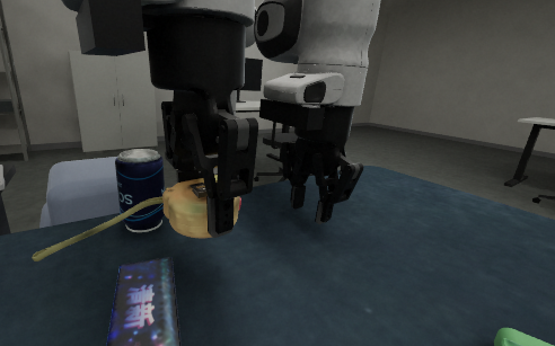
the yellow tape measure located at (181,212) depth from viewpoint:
9 inches
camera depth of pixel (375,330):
11 inches
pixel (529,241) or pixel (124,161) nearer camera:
pixel (124,161)
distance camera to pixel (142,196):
14 inches
